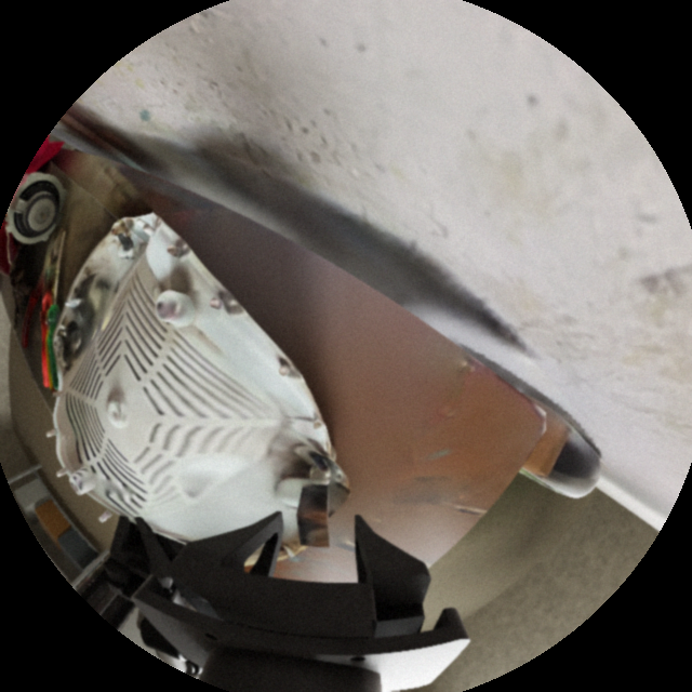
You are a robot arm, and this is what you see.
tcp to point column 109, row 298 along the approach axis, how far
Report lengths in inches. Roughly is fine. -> About 1 in, forward only.
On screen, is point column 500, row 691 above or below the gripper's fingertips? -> In the photo, point column 500, row 691 is below the gripper's fingertips.
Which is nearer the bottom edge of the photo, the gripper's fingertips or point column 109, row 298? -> The gripper's fingertips are closer to the bottom edge than point column 109, row 298.
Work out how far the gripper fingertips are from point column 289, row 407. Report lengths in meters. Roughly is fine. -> 0.08 m.
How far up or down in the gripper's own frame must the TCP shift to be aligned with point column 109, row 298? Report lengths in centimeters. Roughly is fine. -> You'd move 15 cm up.
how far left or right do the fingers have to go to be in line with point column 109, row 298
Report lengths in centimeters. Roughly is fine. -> Roughly 20 cm left.
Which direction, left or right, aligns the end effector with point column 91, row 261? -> Confirmed: left.
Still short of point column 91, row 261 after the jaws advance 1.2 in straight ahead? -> No
